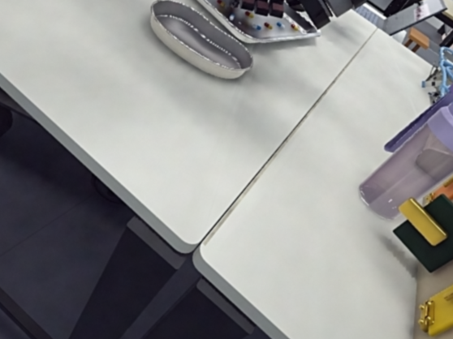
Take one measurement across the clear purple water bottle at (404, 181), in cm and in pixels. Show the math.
Real span ≈ 12.0 cm
Opposite edges: (372, 211), (444, 145)
Span in pixels = √((444 - 372)² + (211 - 145)²) = 98 px
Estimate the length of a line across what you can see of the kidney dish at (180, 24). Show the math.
Real span ≈ 16.9 cm
Opposite edges: (151, 6), (242, 73)
Span in pixels = √((242 - 151)² + (73 - 6)²) = 113 px
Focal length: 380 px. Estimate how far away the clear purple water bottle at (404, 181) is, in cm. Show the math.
Depth = focal length · real span / span in pixels = 380 · 12.0 / 98 = 46.5 cm
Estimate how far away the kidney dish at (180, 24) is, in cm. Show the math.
Depth = focal length · real span / span in pixels = 380 · 16.9 / 113 = 56.8 cm
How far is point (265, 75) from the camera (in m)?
0.625
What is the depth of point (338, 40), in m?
0.947
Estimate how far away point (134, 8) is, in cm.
58.4
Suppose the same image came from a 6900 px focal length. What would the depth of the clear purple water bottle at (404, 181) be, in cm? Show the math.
Depth = focal length · real span / span in pixels = 6900 · 12.0 / 98 = 844.9 cm
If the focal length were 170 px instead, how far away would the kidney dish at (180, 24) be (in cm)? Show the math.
Depth = focal length · real span / span in pixels = 170 · 16.9 / 113 = 25.4 cm
